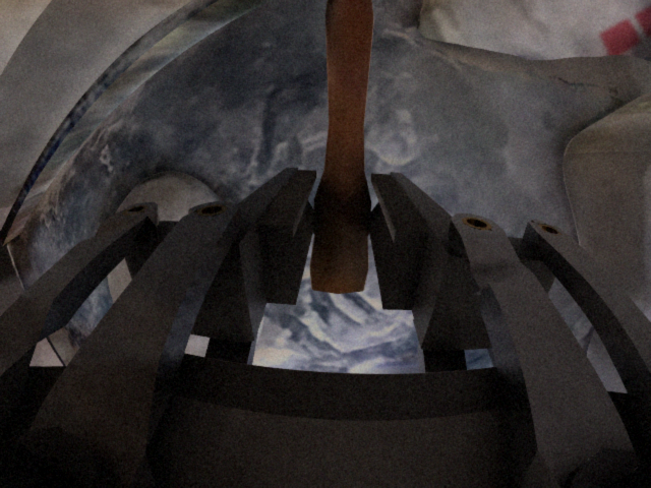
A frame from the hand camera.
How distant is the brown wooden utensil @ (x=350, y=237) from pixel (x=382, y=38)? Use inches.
around 5.3 inches
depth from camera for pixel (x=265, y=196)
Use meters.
around 0.072 meters
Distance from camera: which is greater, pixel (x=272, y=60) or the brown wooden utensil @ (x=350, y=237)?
pixel (x=272, y=60)
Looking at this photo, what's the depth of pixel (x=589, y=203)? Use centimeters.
around 12.4 centimeters
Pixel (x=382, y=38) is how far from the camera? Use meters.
around 0.141 meters
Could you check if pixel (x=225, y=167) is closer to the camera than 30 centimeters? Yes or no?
yes
